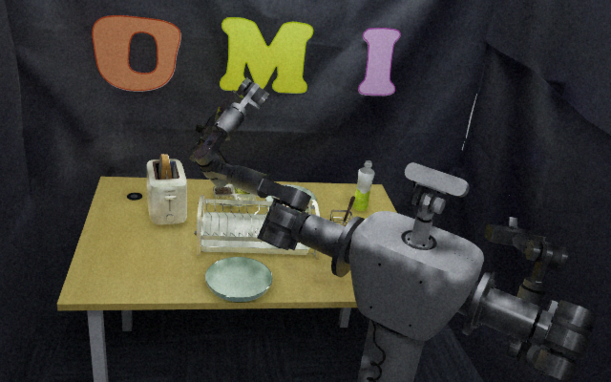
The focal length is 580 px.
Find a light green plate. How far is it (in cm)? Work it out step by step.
Pixel: (229, 278)
Opposite edges: (205, 279), (272, 279)
Apparent size = 272 - 205 = 67 px
Real size ≈ 21.1 cm
Depth = focal length · real size / apparent size = 580 · 21.1 / 67 = 182.7 cm
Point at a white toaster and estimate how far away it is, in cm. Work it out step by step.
Pixel: (166, 189)
Opposite edges: (147, 191), (186, 191)
Apparent size = 186 - 147 = 39 px
Real size ≈ 14.2 cm
Depth = focal length · real size / apparent size = 580 · 14.2 / 39 = 211.2 cm
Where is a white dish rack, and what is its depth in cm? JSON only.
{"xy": [199, 223], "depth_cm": 193.1}
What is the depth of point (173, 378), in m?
2.440
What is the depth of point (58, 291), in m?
2.834
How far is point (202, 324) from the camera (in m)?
2.746
